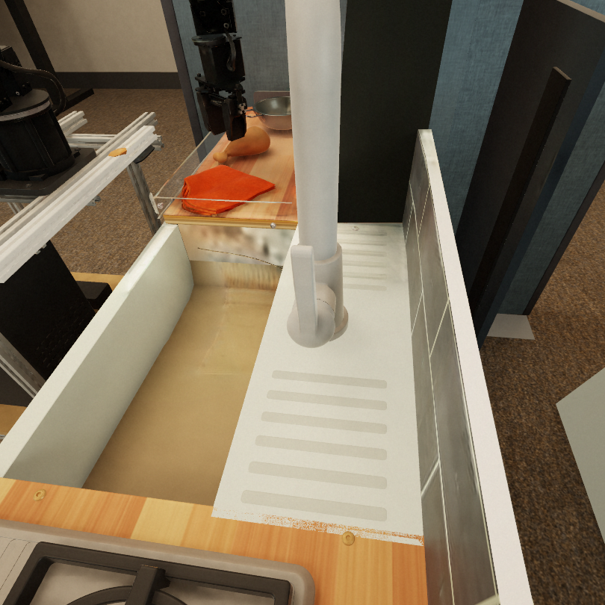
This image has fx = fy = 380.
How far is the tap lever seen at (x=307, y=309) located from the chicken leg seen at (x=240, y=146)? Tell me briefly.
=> 415 mm
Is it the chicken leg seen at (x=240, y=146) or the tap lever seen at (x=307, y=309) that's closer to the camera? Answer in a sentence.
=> The tap lever sits closer.
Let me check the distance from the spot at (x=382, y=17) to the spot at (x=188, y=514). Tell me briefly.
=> Roughly 381 mm.
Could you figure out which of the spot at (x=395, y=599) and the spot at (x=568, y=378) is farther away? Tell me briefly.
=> The spot at (x=568, y=378).
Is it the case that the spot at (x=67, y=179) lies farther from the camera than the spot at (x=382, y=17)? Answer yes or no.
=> Yes
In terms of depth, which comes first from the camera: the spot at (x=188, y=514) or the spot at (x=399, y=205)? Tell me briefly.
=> Looks like the spot at (x=188, y=514).
